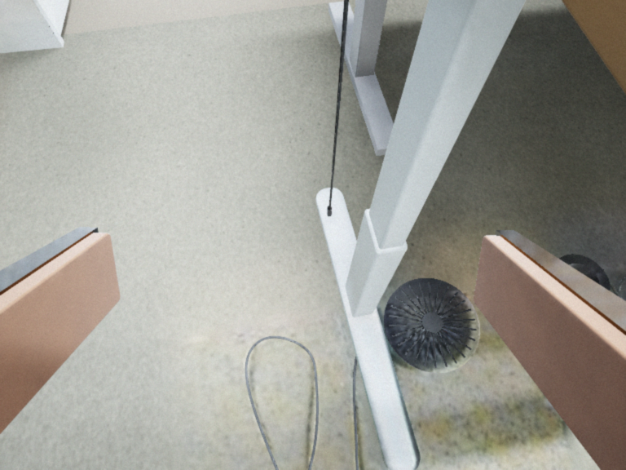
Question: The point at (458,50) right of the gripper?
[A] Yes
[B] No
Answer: [A]

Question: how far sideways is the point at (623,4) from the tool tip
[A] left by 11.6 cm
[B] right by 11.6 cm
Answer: [B]

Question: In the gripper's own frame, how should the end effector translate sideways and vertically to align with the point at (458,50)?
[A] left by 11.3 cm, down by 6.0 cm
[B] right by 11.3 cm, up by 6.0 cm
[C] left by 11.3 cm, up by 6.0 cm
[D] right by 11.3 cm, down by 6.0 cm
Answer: [B]

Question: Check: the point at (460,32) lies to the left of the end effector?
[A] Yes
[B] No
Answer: [B]

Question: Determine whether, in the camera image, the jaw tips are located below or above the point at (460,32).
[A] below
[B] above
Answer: [A]

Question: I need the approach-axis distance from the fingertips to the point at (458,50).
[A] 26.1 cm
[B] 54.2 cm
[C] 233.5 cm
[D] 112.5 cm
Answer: [A]

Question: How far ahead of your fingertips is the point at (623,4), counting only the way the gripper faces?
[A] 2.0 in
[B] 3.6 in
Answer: [B]

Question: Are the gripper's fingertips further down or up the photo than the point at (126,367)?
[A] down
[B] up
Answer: [B]

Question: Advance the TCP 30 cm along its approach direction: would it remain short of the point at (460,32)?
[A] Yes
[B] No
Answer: [B]

